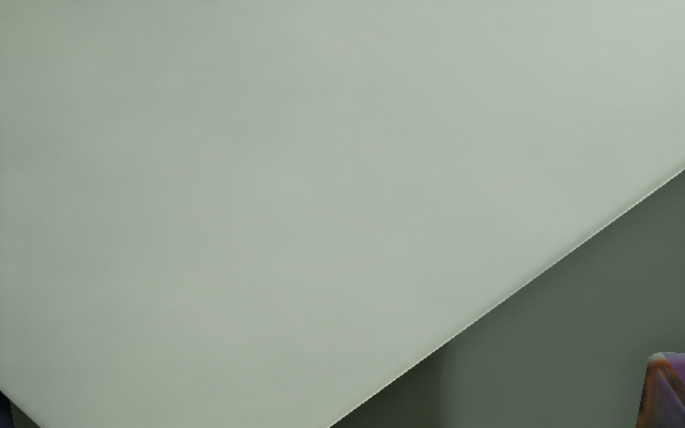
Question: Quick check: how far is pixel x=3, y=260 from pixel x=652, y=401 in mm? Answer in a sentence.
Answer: Taking depth into account, pixel x=3, y=260 and pixel x=652, y=401 are 76 millimetres apart.

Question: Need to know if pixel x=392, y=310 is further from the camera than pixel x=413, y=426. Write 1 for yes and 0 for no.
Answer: 0

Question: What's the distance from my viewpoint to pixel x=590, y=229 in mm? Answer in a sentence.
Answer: Pixel x=590, y=229 is at a depth of 81 millimetres.

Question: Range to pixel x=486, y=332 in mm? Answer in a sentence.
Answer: From the look of it, pixel x=486, y=332 is 122 millimetres from the camera.

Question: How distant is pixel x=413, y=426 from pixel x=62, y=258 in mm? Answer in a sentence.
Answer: distance from pixel x=62, y=258 to pixel x=413, y=426 is roughly 71 millimetres

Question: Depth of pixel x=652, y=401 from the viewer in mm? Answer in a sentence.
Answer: Measured from the camera, pixel x=652, y=401 is 88 millimetres away.

